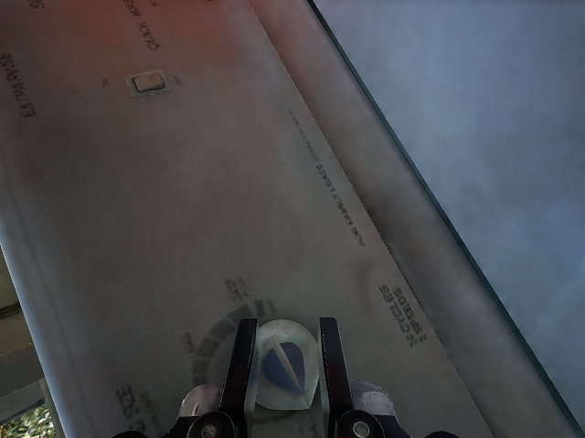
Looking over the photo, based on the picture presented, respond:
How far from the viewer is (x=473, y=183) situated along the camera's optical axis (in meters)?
0.154

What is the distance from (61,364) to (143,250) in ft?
0.182

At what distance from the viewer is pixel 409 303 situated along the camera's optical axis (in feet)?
0.578

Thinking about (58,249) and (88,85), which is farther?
(88,85)

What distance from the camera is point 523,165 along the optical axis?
13.8 centimetres

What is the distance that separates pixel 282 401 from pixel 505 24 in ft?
0.621

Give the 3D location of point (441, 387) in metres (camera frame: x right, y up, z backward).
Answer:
(0.082, -0.092, -0.165)

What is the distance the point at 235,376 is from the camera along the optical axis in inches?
3.68

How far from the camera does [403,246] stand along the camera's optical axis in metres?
0.188

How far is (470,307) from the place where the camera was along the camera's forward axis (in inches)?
6.75

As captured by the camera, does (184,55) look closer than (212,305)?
No

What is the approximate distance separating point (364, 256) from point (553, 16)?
0.432ft

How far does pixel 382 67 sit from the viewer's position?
172 millimetres

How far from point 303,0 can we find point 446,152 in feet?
0.457

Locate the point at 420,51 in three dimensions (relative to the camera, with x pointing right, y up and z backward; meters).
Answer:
(0.066, 0.087, -0.156)

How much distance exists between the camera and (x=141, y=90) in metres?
0.168

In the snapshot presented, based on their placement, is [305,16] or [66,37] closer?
[66,37]

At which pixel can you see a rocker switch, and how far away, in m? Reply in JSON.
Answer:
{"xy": [143, 83], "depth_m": 0.169}
